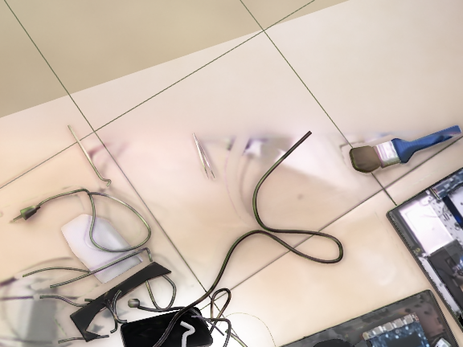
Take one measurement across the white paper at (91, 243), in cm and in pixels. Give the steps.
True size: about 11.1 cm
Edges: (66, 224), (114, 261)
Apparent size = sqrt((114 - 66)^2 + (261 - 224)^2) = 61 px
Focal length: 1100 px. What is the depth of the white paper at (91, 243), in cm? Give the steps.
Depth = focal length * true size / apparent size = 1100 * 11.1 / 61 = 200.2 cm
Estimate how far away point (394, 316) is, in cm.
199.3
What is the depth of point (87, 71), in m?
2.116
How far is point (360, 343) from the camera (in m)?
1.956
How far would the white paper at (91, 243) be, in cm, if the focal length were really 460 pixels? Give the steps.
Depth = focal length * true size / apparent size = 460 * 11.1 / 61 = 83.7 cm
